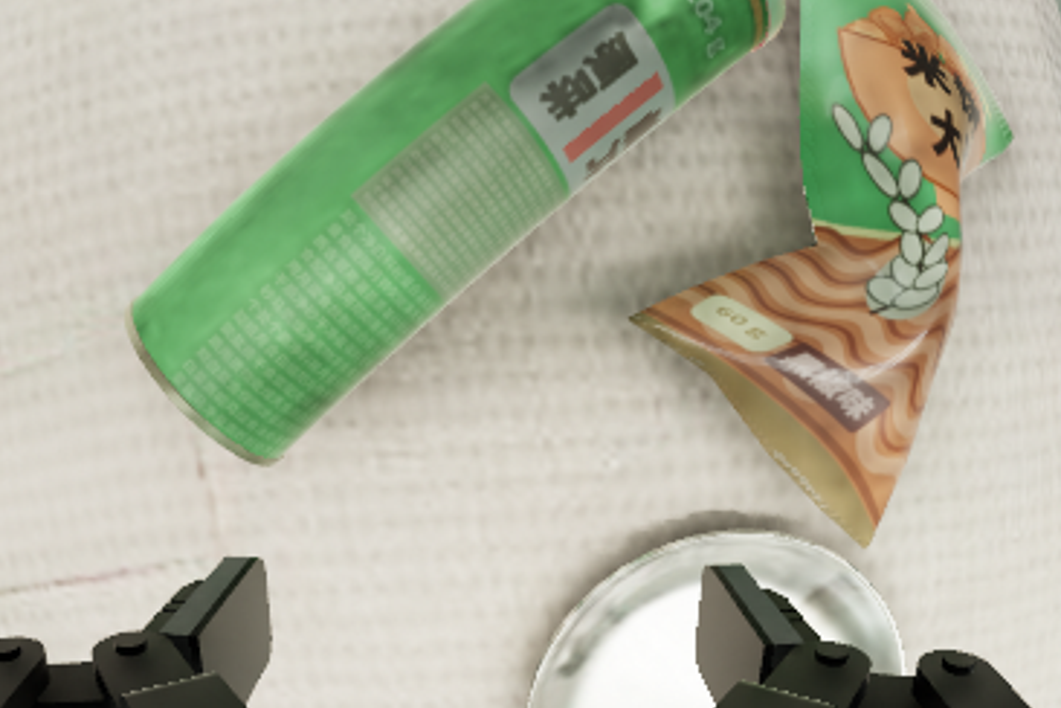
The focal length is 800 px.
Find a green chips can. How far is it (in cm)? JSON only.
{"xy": [407, 146], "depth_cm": 18.9}
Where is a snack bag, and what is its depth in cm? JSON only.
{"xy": [833, 314], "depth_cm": 21.8}
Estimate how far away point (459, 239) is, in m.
0.20
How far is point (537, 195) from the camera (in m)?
0.21
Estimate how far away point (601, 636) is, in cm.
26.5
